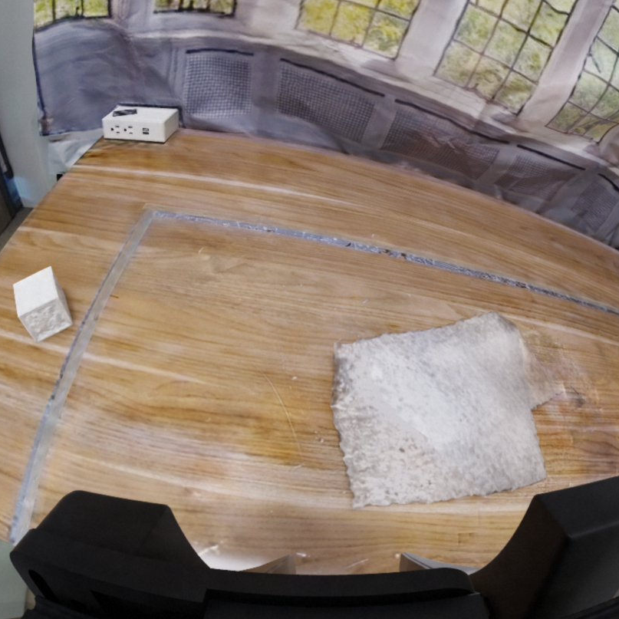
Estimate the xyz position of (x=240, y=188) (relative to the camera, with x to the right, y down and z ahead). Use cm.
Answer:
(-11.2, -19.4, 57.4)

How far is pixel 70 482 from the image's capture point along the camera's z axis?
281 millimetres

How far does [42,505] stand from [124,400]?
141mm

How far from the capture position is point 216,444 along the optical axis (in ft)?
1.097

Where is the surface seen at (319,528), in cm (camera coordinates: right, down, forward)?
(0.6, 19.9, 30.0)

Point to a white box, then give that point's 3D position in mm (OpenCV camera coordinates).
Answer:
[122, 120], at (-357, -357, 589)

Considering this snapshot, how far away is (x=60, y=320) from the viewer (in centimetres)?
36.4

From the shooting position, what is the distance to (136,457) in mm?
311

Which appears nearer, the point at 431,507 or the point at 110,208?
the point at 431,507

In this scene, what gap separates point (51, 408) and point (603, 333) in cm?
83.5

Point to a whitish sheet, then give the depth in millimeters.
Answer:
(392, 417), 359 millimeters

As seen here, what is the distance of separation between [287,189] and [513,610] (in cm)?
60.7

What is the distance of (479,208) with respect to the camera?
2.218ft

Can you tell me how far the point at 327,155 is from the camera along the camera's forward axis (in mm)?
683

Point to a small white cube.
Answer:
[47, 294]

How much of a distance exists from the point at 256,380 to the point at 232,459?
0.088m

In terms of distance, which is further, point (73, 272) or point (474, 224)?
point (474, 224)

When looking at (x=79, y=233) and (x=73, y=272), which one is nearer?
(x=73, y=272)

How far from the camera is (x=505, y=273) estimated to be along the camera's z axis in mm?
566

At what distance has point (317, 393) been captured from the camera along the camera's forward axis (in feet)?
1.263
